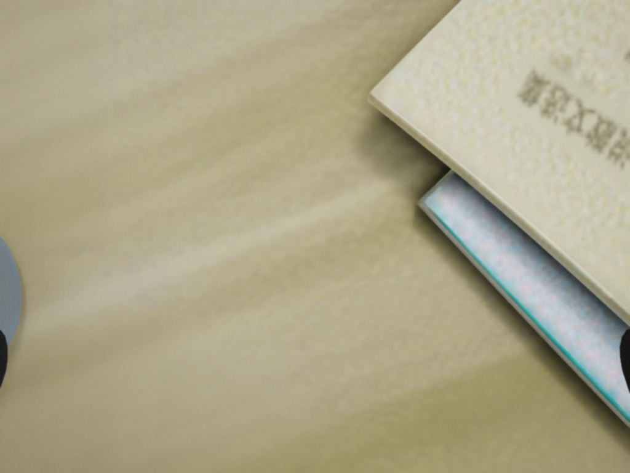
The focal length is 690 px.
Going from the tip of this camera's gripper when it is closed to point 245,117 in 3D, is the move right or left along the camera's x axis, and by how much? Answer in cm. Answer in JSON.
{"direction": "left", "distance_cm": 2.6}

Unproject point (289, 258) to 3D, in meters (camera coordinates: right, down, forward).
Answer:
(-0.010, 0.008, 0.258)

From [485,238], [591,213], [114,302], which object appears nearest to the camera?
[591,213]

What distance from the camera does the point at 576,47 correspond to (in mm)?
219

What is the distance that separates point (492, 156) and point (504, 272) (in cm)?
4.4

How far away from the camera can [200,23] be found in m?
0.256

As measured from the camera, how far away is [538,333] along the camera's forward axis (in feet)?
0.837

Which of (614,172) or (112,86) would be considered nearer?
(614,172)

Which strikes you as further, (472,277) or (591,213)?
(472,277)

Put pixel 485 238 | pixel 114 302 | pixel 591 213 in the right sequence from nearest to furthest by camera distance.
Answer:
pixel 591 213 → pixel 485 238 → pixel 114 302

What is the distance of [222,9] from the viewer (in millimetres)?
255

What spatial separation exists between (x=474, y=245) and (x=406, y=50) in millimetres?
77

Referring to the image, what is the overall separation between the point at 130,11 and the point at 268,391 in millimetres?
151

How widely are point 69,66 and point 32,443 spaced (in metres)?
0.143

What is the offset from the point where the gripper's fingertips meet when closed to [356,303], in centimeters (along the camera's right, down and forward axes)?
(1.6, 1.5, 15.4)

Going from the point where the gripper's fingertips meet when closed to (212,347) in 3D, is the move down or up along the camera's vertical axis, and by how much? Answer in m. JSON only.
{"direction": "down", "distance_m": 0.031}

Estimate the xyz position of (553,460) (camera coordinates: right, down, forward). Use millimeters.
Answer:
(90, 84, 259)

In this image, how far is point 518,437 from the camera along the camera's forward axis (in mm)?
258

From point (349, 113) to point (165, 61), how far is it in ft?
0.235

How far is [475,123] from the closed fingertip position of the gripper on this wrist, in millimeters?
134

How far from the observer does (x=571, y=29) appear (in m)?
0.219

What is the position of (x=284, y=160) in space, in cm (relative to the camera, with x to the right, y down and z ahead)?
(-1.1, -2.8, 25.7)

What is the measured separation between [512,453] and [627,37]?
0.153 metres

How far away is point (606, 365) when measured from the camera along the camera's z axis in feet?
0.784

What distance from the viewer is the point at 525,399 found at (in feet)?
0.846

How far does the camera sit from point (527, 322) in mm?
257

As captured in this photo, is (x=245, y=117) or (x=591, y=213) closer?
(x=591, y=213)
